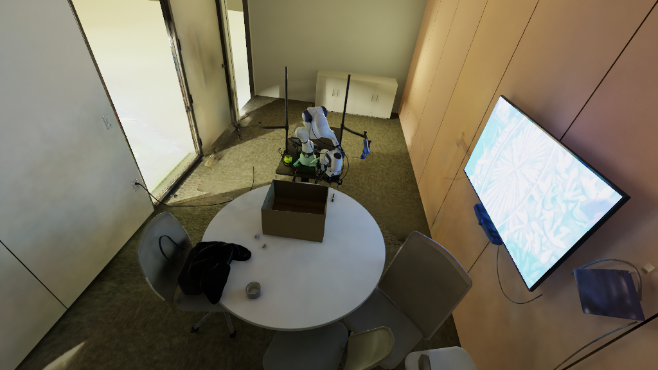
Q: Where along the depth axis is the cardboard box near (x=299, y=207), counting from the camera? No need to be exact.
A: 2.4 m.
Q: How much is the distance from the black cloth near (x=217, y=261) to the cardboard box near (x=299, y=207)? No need to be exact.
A: 0.8 m.
Q: Report the depth value at the black cloth near (x=217, y=261). No need to be exact.
A: 1.8 m.
Q: Who is nearer to the camera, point (x=486, y=243) or point (x=372, y=176)?
A: Point (x=486, y=243).
